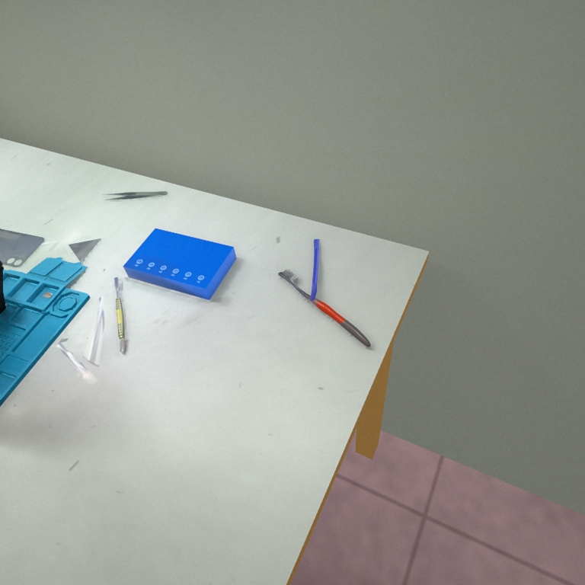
Prompt: How far does the camera sit from point 318,244?
(1) 736mm
(2) 241mm
(3) 138mm
(4) 421mm
Response: (1) 736mm

Prompt: Please report the distance between the lens and the toothbrush @ 318,304.
(1) 648mm
(2) 418mm
(3) 269mm
(4) 1005mm
Response: (1) 648mm

Prompt: is the grey phone back cover @ 13,241 closer than 500mm to the camera
(1) Yes
(2) No
Response: (2) No

Prompt: Distance between the grey phone back cover @ 13,241 and point 42,292 please
(1) 315mm
(2) 162mm
(3) 612mm
Response: (2) 162mm

